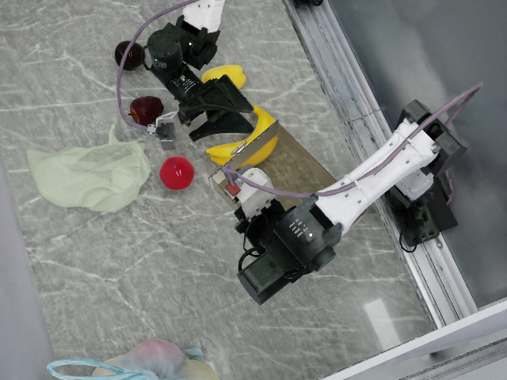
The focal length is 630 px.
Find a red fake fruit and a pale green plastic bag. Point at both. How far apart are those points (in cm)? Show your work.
Red fake fruit: at (181, 179), depth ≈ 127.4 cm
Pale green plastic bag: at (62, 184), depth ≈ 119.4 cm
Difference in the image plane ≈ 21.4 cm
Depth difference = 127.4 - 119.4 = 8.0 cm
Straight-line distance = √(difference in the image plane² + depth difference²) = √(21.4² + 8.0²) = 22.8 cm
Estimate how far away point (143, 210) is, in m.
1.32
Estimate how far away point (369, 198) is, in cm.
84.4
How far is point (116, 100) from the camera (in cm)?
140.2
